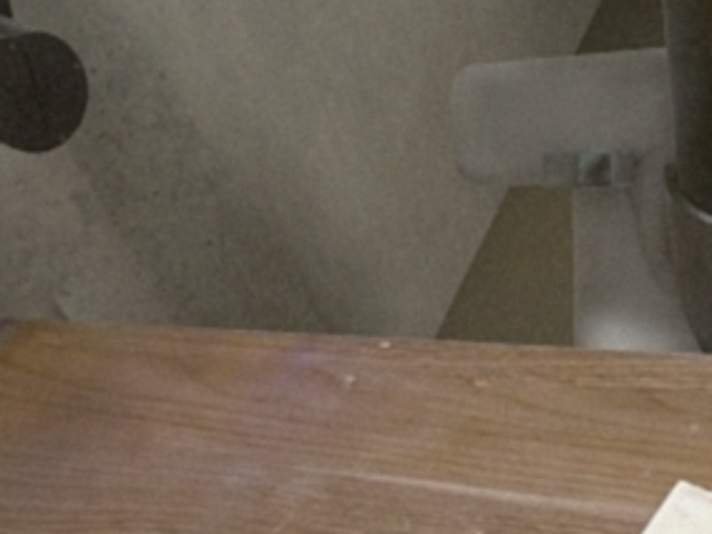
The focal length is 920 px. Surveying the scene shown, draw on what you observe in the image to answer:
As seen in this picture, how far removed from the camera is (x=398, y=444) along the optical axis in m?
0.509

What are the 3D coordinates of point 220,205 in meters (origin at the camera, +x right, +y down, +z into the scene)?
(-0.184, -0.081, 1.321)

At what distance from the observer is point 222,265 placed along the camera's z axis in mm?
1324

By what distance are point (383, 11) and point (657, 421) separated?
4.511 ft

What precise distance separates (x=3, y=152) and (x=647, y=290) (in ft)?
2.211

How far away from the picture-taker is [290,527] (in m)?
0.485

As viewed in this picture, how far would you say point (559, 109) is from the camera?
0.773 m

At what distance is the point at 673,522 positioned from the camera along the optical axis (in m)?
0.354

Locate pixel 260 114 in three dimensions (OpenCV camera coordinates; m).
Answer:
(-0.134, -0.217, 1.403)

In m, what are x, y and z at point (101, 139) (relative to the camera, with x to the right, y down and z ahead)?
(-0.292, -0.143, 1.135)

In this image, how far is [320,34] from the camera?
1.545 meters

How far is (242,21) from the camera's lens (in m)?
1.369

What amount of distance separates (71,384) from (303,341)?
0.169 metres

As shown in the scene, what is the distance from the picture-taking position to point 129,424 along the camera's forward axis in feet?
1.958

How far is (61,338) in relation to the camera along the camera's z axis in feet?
2.296
